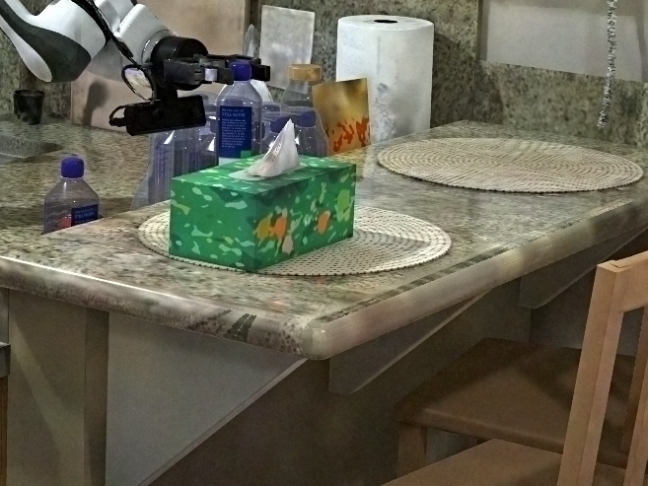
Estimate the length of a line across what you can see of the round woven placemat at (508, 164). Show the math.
Physical size: about 39.7 cm
Endpoints: (376, 157), (643, 173)
Apparent size = sqrt((643 - 376)^2 + (173 - 157)^2) = 267 px
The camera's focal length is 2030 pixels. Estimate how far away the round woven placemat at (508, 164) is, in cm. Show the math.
Depth = focal length * physical size / apparent size = 2030 * 39.7 / 267 = 301.8 cm
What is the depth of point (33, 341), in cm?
244.1
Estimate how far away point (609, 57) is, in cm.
320.2
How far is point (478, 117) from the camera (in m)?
3.392
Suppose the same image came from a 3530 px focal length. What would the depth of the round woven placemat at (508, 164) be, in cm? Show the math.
Depth = focal length * physical size / apparent size = 3530 * 39.7 / 267 = 524.9 cm
